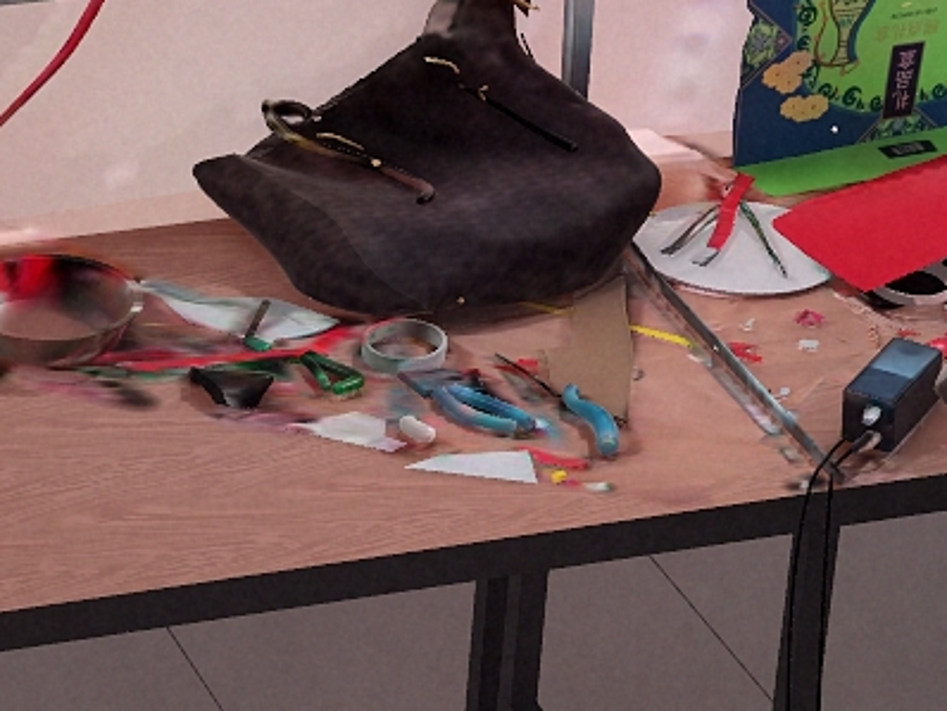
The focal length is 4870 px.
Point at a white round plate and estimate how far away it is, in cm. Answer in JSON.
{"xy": [731, 272], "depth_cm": 462.0}
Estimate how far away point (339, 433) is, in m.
4.32
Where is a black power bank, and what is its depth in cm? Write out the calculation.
Pixel: (895, 376)
Endpoints: (863, 368), (918, 423)
Size in pixels = sqrt((918 - 863)^2 + (423 - 368)^2) = 78 px
Real size ≈ 7.1 cm
Distance = focal length * real size / size in pixels = 4870 * 7.1 / 78 = 443.3 cm
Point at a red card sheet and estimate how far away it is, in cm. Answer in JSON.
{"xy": [881, 250], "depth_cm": 463.1}
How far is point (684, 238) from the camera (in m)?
4.67
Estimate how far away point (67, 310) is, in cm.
450.3
